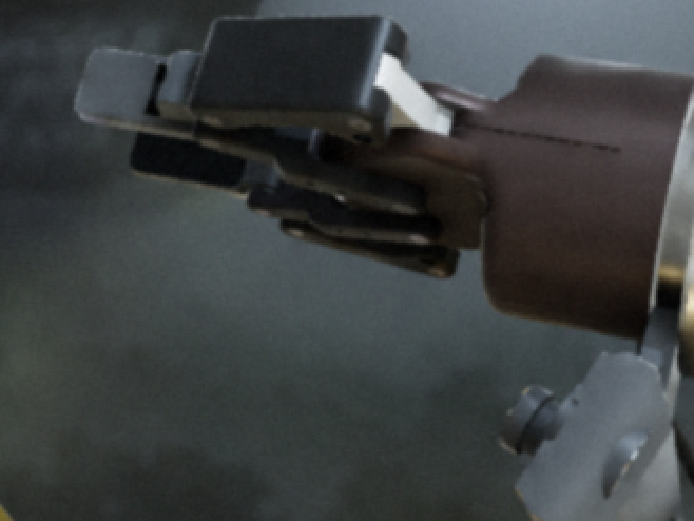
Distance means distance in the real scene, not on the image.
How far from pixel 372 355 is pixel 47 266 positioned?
0.455 feet

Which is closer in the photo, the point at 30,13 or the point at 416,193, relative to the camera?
the point at 416,193

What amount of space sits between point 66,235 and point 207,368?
3.13 inches

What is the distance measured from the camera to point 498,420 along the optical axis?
0.64m

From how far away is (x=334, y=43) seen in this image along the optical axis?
0.39 metres

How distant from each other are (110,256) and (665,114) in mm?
296

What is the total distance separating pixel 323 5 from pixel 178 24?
62 millimetres

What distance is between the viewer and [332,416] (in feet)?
2.08

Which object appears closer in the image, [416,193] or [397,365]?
[416,193]

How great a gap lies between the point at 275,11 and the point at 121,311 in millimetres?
142

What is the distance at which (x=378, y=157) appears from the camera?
41.4 cm

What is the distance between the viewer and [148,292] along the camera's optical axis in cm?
63.0

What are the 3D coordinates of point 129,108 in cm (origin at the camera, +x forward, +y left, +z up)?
(44.1, 6.2, 4.4)

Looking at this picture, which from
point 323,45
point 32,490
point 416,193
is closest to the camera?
point 323,45

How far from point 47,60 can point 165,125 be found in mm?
215

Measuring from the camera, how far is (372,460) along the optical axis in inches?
24.96

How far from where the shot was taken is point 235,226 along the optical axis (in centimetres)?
63.7

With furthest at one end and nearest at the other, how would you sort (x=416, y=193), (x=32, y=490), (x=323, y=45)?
(x=32, y=490), (x=416, y=193), (x=323, y=45)

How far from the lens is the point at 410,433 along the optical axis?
0.64 m

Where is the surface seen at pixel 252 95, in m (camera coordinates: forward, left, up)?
(0.396, 0.025, 0.042)

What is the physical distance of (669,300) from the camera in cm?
40.4

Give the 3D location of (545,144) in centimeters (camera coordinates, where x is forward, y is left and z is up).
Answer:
(39.9, -5.1, 3.0)

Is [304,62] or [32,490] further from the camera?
[32,490]
